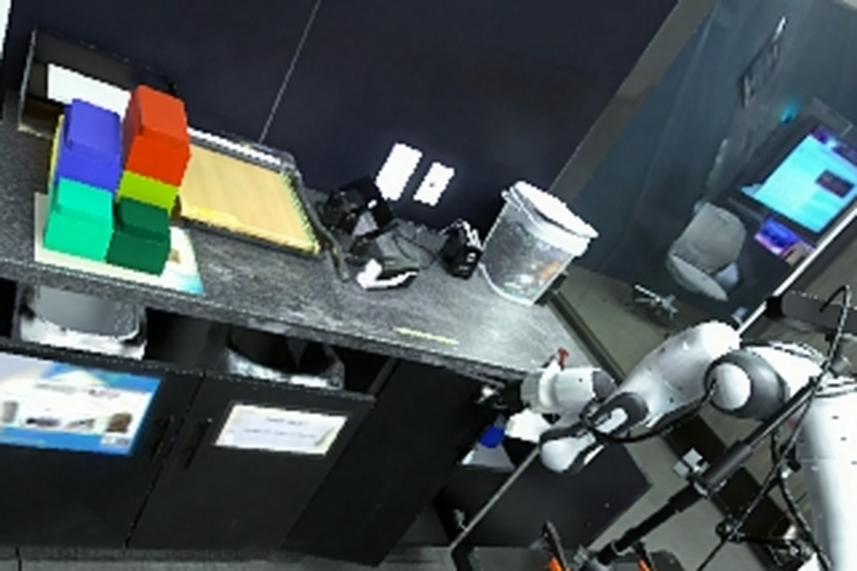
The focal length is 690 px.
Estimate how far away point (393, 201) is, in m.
1.943
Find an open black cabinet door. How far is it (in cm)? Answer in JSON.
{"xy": [383, 508], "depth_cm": 183.3}
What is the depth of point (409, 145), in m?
1.837
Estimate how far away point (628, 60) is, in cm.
186.4
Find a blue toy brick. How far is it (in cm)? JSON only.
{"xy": [89, 158], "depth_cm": 113.2}
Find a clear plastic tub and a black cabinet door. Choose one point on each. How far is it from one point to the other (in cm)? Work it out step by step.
Clear plastic tub: at (535, 230), depth ≈ 179.6 cm
Black cabinet door: at (217, 481), depth ≈ 159.2 cm
Gap across the image ≈ 100.0 cm
Depth gap = 179.6 − 159.2 = 20.4 cm
Total distance = √(gap across the image² + depth gap²) = √(100.0² + 20.4²) = 102.1 cm
